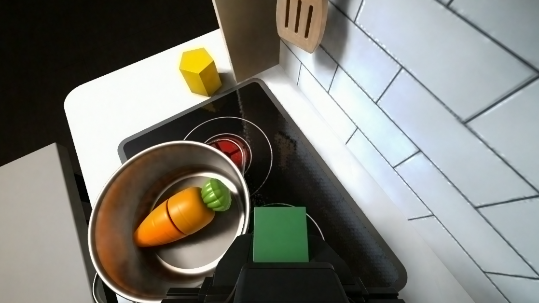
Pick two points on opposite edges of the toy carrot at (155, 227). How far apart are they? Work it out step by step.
Real size ≈ 2.9 cm
Edge pixels: (148, 214), (164, 244)
Apparent size = √((164 − 148)² + (244 − 214)²) = 34 px
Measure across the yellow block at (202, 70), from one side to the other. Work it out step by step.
Real size ≈ 4.1 cm
Edge pixels: (185, 80), (215, 64)
Apparent size = √((215 − 185)² + (80 − 64)²) = 34 px
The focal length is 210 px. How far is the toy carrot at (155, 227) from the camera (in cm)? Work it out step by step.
Distance from the camera = focal length × real size / apparent size = 210 × 2.9 / 34 = 17.9 cm
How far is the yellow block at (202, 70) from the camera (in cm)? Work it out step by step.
Distance from the camera = focal length × real size / apparent size = 210 × 4.1 / 34 = 25.3 cm
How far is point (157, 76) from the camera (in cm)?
28.1
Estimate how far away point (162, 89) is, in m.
0.27
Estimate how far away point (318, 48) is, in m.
0.20
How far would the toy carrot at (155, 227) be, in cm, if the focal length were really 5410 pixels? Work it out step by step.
Distance from the camera = focal length × real size / apparent size = 5410 × 2.9 / 34 = 461.4 cm
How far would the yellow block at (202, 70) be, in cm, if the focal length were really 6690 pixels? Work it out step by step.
Distance from the camera = focal length × real size / apparent size = 6690 × 4.1 / 34 = 806.7 cm
